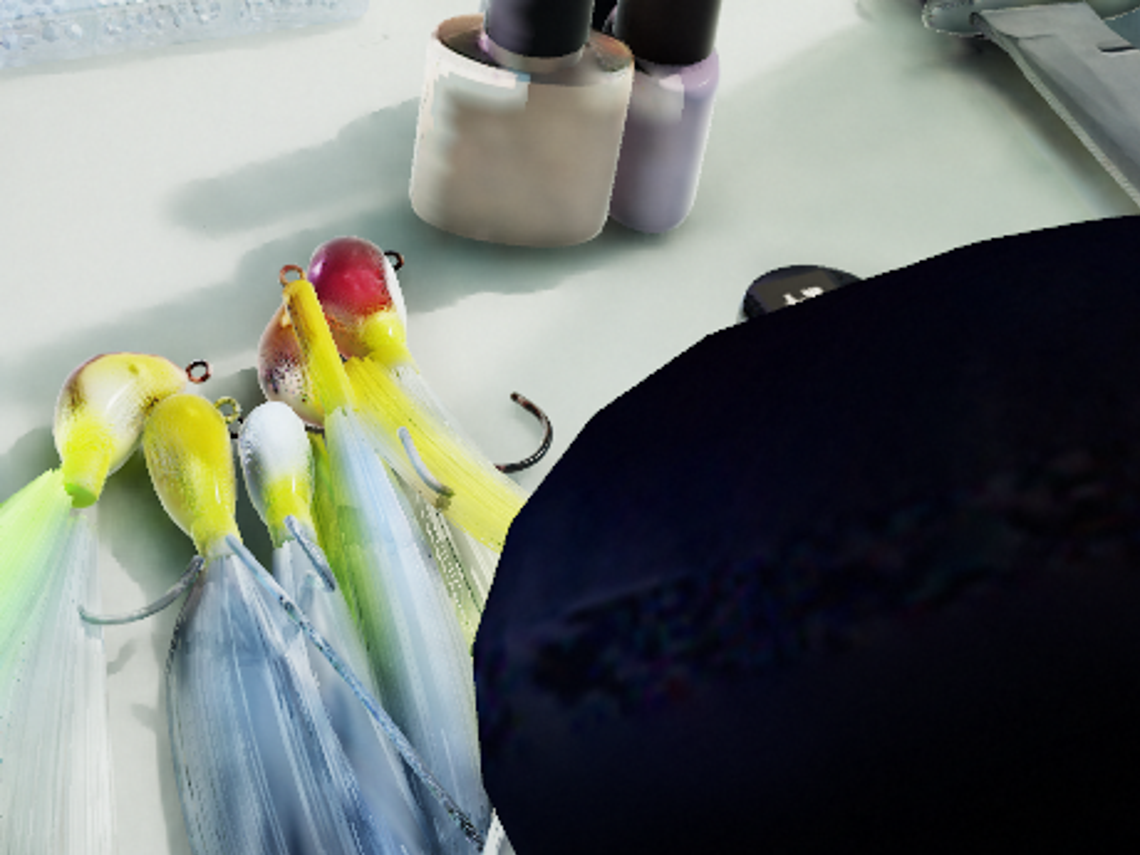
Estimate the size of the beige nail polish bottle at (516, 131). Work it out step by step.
Real size ≈ 3.4 cm
Opposite edges: (418, 119), (619, 145)
Size in the image = sqrt((619 - 418)^2 + (145 - 119)^2) = 203 px
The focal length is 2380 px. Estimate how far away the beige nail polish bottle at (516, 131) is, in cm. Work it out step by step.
Depth = focal length * real size / size in the image = 2380 * 3.4 / 203 = 39.9 cm
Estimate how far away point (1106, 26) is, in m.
0.474
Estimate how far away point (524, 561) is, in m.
0.180
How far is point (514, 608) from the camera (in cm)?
17.7
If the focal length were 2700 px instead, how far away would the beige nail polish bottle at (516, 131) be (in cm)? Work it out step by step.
Depth = focal length * real size / size in the image = 2700 * 3.4 / 203 = 45.2 cm
